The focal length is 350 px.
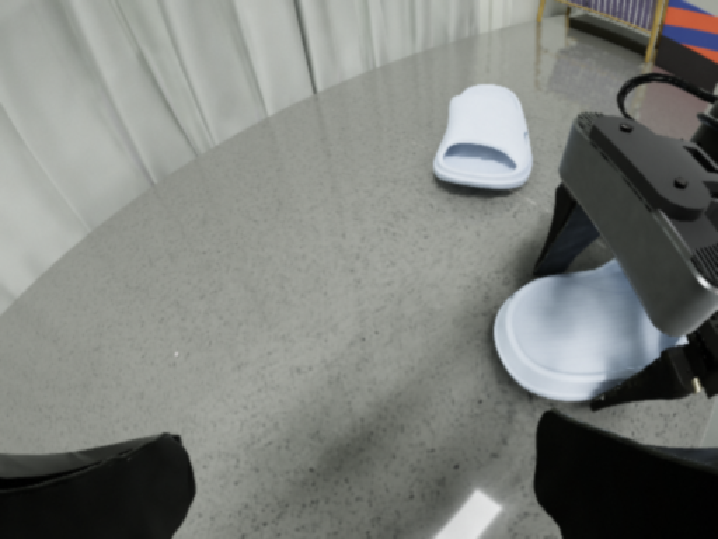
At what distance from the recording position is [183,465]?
68 mm

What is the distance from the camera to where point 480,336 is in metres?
0.233

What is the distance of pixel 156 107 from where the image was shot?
0.359 m

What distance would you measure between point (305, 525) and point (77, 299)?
33.0 centimetres

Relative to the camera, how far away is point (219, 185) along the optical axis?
378 mm

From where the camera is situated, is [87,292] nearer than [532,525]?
No

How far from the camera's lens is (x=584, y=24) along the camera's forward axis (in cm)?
68.4

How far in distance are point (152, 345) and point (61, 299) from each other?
0.590 feet

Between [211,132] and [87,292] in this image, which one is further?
[211,132]

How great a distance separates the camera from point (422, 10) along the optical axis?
1.741 feet

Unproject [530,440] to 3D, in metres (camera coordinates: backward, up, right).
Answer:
(-0.184, -0.106, 0.107)

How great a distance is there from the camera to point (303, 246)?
0.995 feet

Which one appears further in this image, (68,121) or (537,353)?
(68,121)

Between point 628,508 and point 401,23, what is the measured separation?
29.70 inches

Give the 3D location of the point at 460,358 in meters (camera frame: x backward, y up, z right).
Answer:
(-0.225, -0.060, 0.068)

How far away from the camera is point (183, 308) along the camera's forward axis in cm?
27.8
